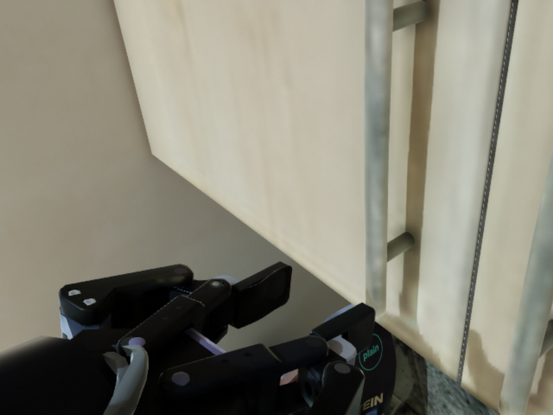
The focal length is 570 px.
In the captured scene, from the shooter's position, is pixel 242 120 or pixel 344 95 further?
pixel 242 120

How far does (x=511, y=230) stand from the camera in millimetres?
263

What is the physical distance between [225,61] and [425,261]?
201 millimetres

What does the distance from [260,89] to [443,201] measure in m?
0.157

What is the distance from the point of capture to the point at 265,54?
364 mm

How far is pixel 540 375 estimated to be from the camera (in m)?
0.288

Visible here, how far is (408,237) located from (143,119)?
0.364 metres

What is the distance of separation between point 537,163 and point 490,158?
0.024 m

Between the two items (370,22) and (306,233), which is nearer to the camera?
(370,22)

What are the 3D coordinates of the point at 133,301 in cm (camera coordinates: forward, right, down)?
(25.0, -6.3, 4.1)

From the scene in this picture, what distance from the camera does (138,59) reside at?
0.538 metres

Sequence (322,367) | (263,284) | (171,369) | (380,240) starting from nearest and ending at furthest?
(171,369)
(322,367)
(263,284)
(380,240)

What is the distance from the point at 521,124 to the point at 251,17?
0.192m

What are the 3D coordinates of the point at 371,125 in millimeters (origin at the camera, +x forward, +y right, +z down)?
(261, 44, -37)

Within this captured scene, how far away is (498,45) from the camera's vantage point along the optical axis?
0.750ft

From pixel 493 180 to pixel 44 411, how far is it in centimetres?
20.5

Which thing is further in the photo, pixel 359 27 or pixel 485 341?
pixel 485 341

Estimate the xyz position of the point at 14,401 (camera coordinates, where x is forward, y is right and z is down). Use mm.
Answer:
(152, -70, 52)

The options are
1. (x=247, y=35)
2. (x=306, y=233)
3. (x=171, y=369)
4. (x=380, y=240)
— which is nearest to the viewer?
(x=171, y=369)

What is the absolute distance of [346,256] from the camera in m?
0.389

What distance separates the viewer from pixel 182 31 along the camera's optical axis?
0.443 m

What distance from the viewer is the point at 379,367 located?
0.808 metres

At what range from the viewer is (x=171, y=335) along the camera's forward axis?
217 mm
